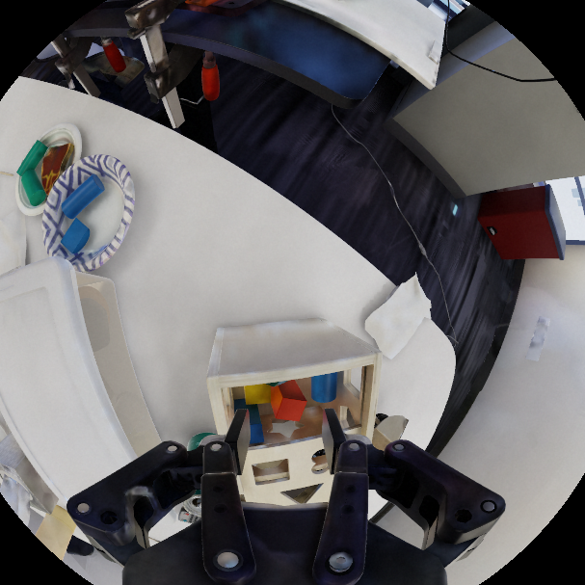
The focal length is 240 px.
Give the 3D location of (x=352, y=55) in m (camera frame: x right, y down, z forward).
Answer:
(0.058, -0.222, 0.140)

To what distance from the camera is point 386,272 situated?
3.917 feet

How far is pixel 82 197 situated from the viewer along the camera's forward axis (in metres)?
0.197

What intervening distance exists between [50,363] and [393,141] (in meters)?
1.616

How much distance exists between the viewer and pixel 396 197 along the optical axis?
1.168 metres

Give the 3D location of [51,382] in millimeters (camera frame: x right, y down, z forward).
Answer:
(-224, 82, 129)

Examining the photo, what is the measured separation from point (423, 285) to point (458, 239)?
47.3 centimetres

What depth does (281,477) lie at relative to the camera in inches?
7.57

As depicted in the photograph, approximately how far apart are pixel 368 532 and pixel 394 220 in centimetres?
133.7

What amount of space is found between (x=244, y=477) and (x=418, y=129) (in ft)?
5.024

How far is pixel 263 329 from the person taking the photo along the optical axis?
10.62 inches

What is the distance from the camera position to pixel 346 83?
142 mm

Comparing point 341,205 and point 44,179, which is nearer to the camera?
point 44,179

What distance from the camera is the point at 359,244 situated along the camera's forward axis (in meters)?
1.139

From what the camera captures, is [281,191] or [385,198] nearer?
[281,191]

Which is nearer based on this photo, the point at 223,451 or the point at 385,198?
the point at 223,451

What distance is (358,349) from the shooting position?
19.0 cm
